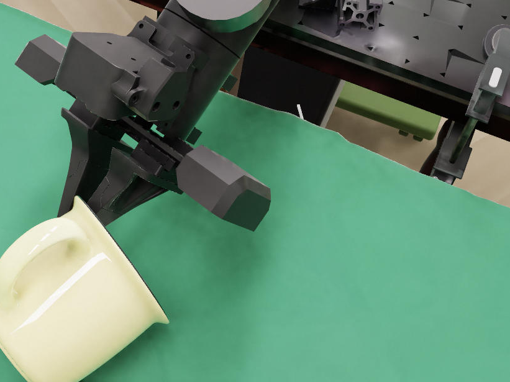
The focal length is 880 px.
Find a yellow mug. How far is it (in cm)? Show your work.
Position in the image: (83, 283)
Endpoints: (0, 347), (127, 256)
Span in pixels = √((127 − 0)² + (347 − 256)²) = 156 px
True span ≈ 8.7 cm
Depth = focal length × true span / span in pixels = 880 × 8.7 / 156 = 49.1 cm
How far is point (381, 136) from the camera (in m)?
1.668
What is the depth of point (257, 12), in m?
0.473
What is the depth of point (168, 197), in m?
0.658
